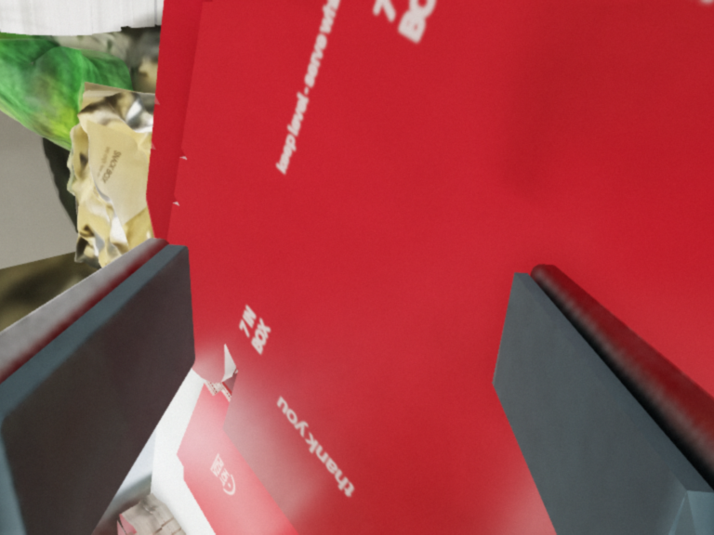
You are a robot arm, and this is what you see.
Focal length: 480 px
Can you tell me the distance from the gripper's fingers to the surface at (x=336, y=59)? The surface at (x=336, y=59) sits 7.5 centimetres from the gripper's fingertips.
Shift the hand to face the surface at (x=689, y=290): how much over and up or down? Relative to where the gripper currently aims, the surface at (x=689, y=290) lies 5.9 centimetres right and 0.2 centimetres up.
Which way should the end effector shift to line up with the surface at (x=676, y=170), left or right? The side of the gripper that the surface at (x=676, y=170) is on is the right.
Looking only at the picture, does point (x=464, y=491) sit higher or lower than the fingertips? In the picture, point (x=464, y=491) appears lower than the fingertips.
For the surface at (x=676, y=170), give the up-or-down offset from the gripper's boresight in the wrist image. Looking through the wrist camera, the vertical separation between the gripper's forward line and the surface at (x=676, y=170) is 2.2 centimetres up.
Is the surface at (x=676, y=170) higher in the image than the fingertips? Yes.
